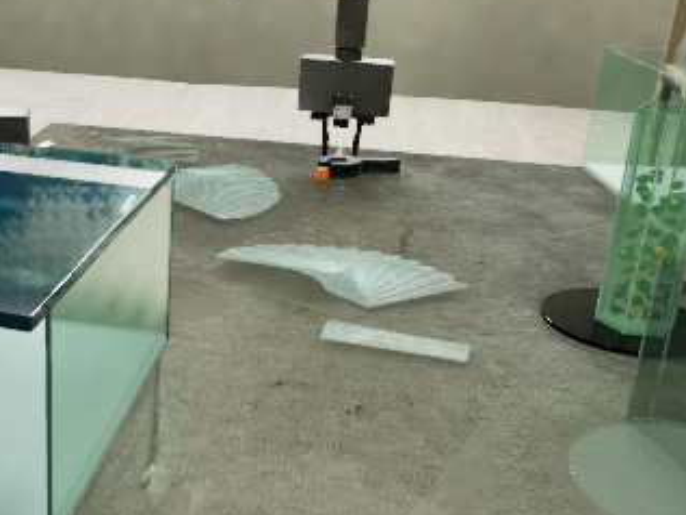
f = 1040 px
camera range to the glass vase located at [667, 143]	1063 millimetres
depth at the glass fan located at [245, 193]	1474 millimetres
the spot at pixel [72, 193] observed depth	779 millimetres
the spot at pixel [143, 172] z-depth	851 millimetres
camera-to-spot at pixel [349, 48] distance	1632 millimetres
the spot at pixel [115, 219] depth (from camera)	730 millimetres
Distance (the glass vase located at [667, 143], the spot at pixel [156, 185])	519 millimetres
